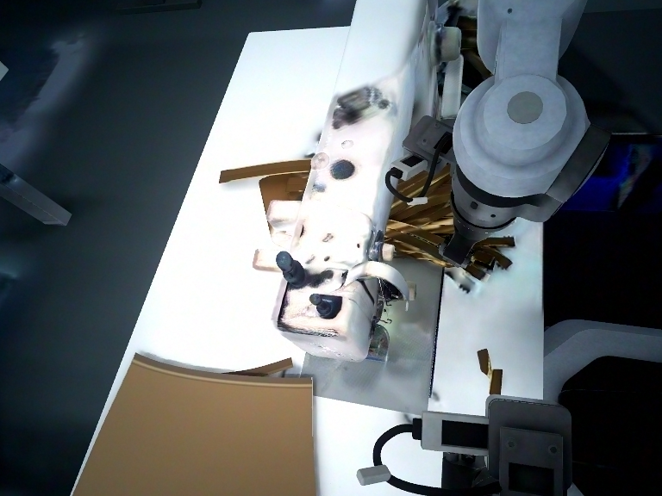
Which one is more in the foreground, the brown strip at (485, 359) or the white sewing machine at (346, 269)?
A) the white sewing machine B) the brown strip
A) the white sewing machine
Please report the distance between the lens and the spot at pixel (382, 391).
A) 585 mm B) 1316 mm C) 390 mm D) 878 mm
A) 585 mm
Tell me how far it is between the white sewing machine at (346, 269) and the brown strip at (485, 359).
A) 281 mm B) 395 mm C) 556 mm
A) 281 mm
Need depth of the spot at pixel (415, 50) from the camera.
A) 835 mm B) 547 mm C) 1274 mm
B) 547 mm
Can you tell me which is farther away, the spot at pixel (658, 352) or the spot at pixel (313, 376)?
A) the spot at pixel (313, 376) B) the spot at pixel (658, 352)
B) the spot at pixel (658, 352)
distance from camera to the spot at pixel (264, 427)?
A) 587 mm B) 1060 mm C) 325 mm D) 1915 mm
A) 587 mm
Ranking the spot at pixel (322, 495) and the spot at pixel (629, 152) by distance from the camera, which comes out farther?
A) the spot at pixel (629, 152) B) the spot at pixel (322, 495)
A) the spot at pixel (629, 152)
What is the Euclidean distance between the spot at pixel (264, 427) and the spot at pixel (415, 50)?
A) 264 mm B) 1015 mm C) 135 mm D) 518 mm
D) 518 mm
